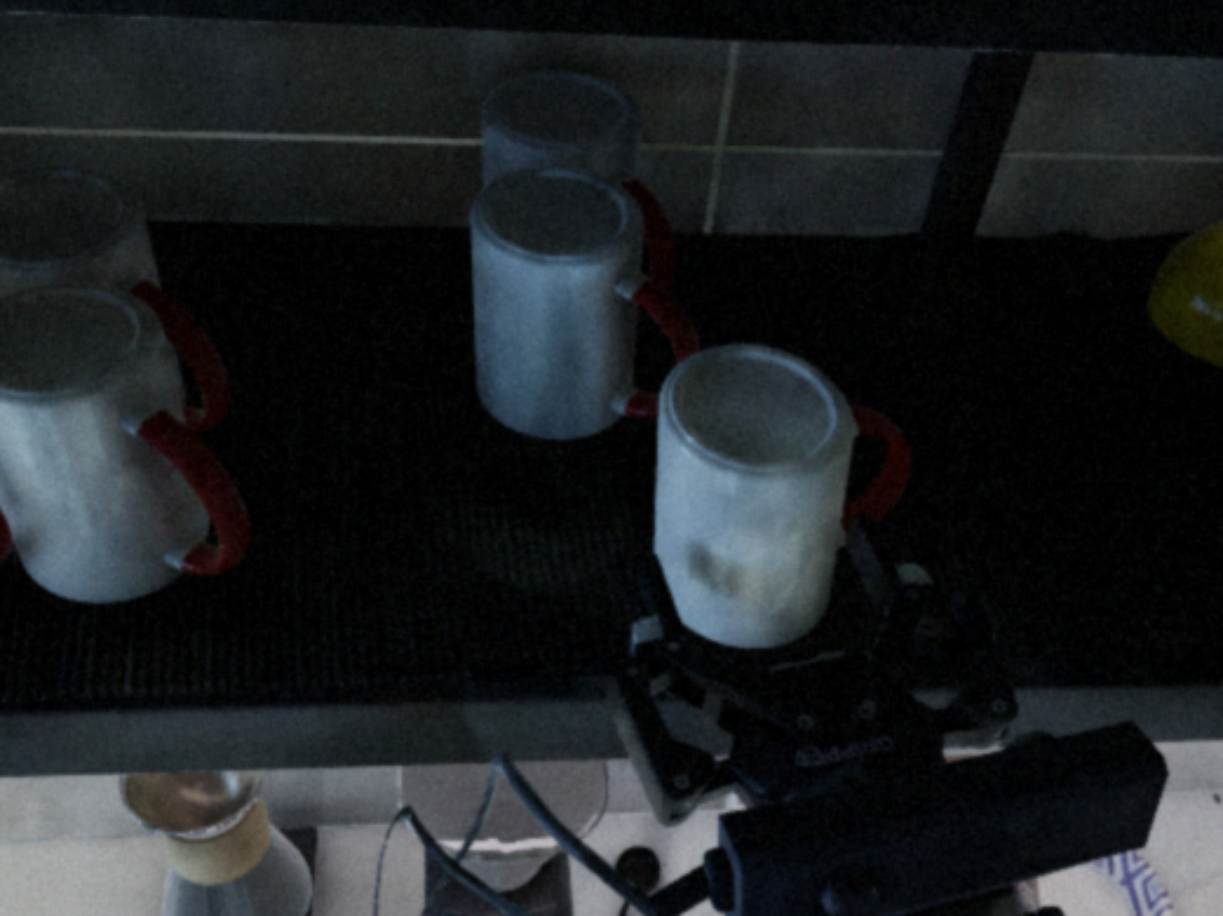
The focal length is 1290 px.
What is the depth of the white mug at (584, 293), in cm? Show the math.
Physical span ~ 12.7 cm
Edges: (580, 169), (590, 434)
Span in the image = sqrt((590 - 580)**2 + (434 - 169)**2) = 265 px
Depth = focal length * physical span / span in the image = 1290 * 12.7 / 265 = 61.8 cm
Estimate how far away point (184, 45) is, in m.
0.67
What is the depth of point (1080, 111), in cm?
74.1
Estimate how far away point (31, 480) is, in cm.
49.9
